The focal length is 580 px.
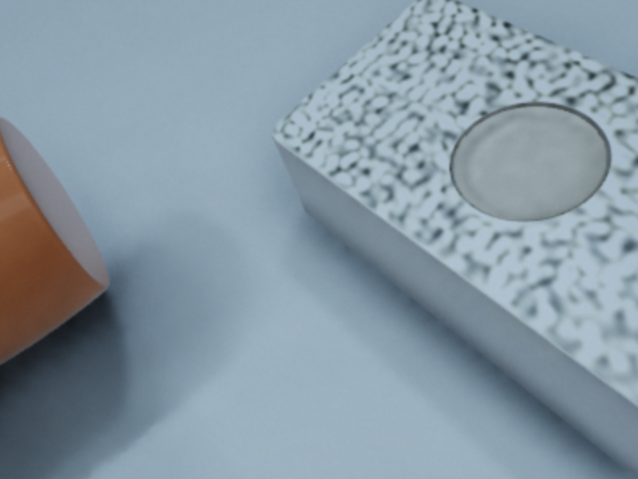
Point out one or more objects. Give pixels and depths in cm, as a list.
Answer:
- white block [529,216]: 7.9 cm

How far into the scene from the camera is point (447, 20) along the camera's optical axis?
0.330 ft

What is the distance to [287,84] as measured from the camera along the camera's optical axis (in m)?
0.135

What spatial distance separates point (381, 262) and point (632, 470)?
46mm

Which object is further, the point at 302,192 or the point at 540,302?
the point at 302,192

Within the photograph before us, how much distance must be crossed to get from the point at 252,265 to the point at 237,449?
0.116ft

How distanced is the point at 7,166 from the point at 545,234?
0.237 ft

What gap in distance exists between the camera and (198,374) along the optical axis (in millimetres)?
102

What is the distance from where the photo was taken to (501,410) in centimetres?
8.8

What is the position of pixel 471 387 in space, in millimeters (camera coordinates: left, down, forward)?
(-23, 23, 90)

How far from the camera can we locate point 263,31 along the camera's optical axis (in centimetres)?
14.6

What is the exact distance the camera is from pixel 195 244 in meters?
0.118

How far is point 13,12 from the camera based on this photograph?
7.18 inches

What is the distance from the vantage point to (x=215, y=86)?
141 millimetres

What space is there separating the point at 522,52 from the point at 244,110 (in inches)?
2.44

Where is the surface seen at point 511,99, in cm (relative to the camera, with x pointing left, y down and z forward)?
(-2.7, -1.9, 8.9)
